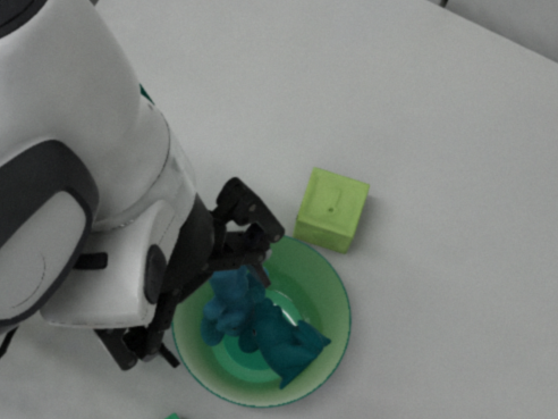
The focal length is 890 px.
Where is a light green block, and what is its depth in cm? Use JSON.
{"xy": [320, 225], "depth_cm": 80.2}
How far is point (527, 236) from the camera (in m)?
0.854
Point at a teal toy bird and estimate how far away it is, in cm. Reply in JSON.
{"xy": [293, 346], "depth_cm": 75.6}
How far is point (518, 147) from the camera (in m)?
0.878
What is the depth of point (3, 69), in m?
0.380
